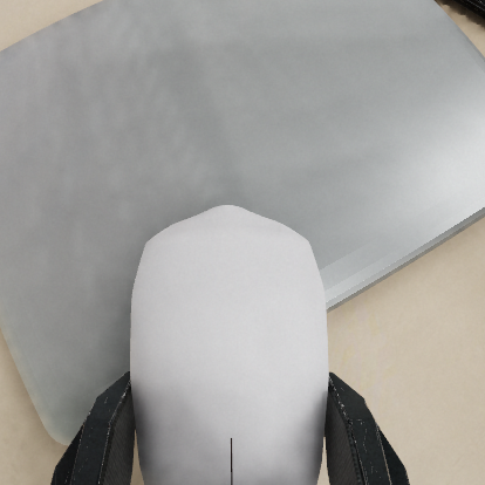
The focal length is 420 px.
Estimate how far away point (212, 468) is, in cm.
11.6
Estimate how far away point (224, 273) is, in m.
0.122
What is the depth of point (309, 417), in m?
0.121
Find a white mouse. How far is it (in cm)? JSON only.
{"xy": [234, 328], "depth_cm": 11.8}
